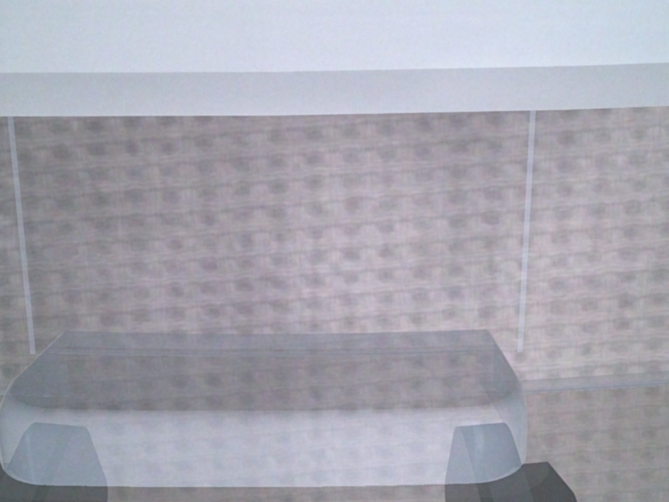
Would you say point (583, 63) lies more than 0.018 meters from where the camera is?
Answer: yes
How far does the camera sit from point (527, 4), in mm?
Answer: About 33 millimeters.
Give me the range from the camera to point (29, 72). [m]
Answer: About 0.033 meters from the camera.
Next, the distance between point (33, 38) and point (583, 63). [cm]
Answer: It comes to 2.4 centimeters.
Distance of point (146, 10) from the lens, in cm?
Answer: Estimated at 3.3 centimeters.
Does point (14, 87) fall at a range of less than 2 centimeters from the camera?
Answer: no
